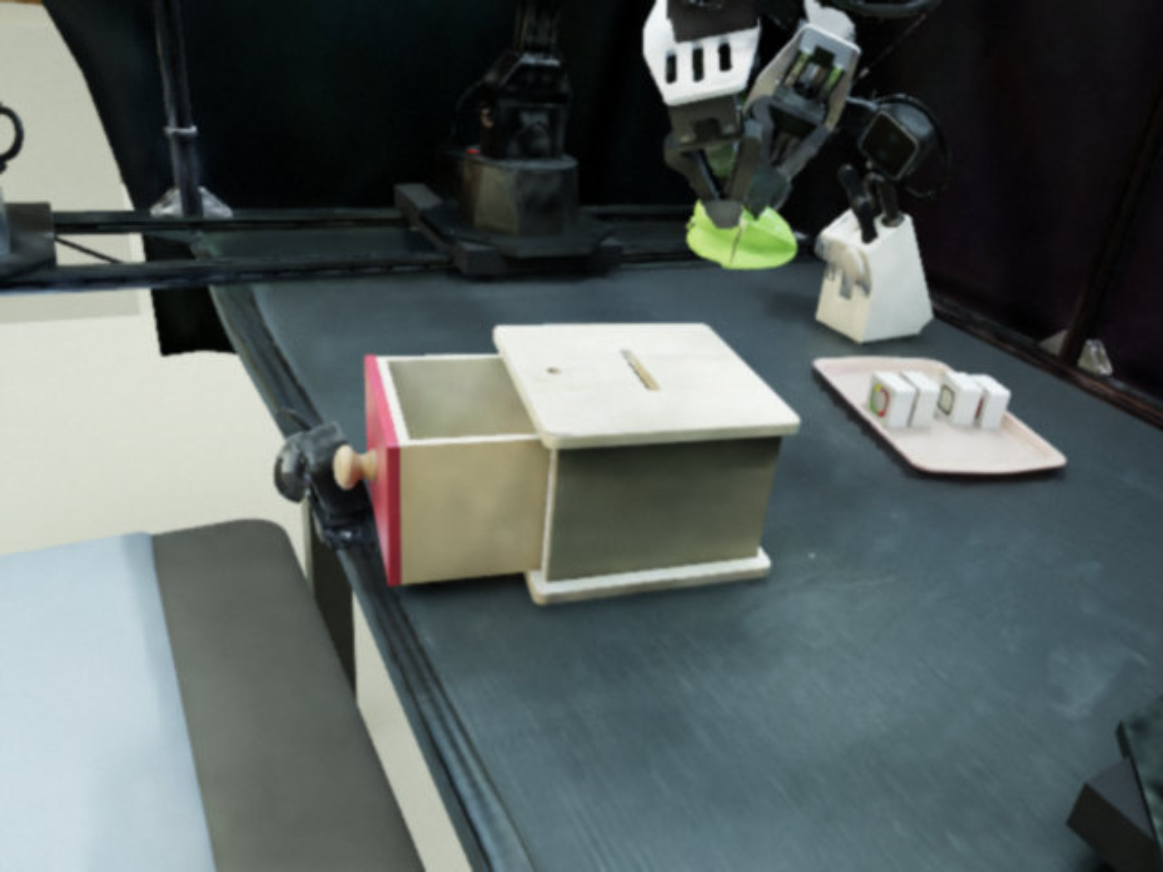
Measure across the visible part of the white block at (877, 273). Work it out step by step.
Real size ≈ 10.3 cm
Endpoints: (823, 283), (921, 265)
Apparent size = √((921 - 823)² + (283 - 265)²) = 100 px
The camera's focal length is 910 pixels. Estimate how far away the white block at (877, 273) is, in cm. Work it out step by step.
Depth = focal length · real size / apparent size = 910 · 10.3 / 100 = 93.7 cm
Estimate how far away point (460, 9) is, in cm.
111.2
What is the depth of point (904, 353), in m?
0.965
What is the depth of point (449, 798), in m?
0.408
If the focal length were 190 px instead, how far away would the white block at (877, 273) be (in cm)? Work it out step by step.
Depth = focal length · real size / apparent size = 190 · 10.3 / 100 = 19.6 cm
